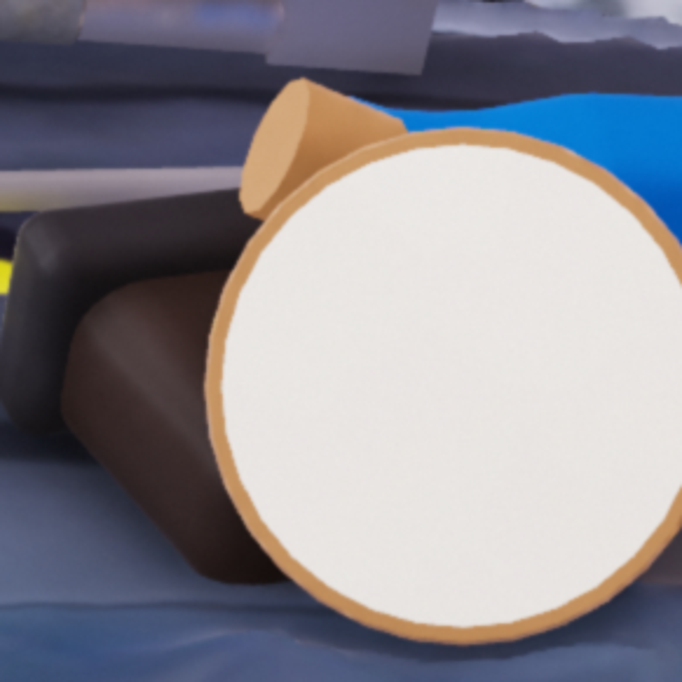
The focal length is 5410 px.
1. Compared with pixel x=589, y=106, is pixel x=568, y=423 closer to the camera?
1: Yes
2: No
1
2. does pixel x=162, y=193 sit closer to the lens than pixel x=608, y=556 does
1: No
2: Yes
1
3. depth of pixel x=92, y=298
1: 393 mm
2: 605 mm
2
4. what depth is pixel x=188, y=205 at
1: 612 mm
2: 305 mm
1
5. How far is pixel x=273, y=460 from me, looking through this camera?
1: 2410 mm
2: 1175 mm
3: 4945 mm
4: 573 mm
4
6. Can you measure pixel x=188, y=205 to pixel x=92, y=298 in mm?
17 mm
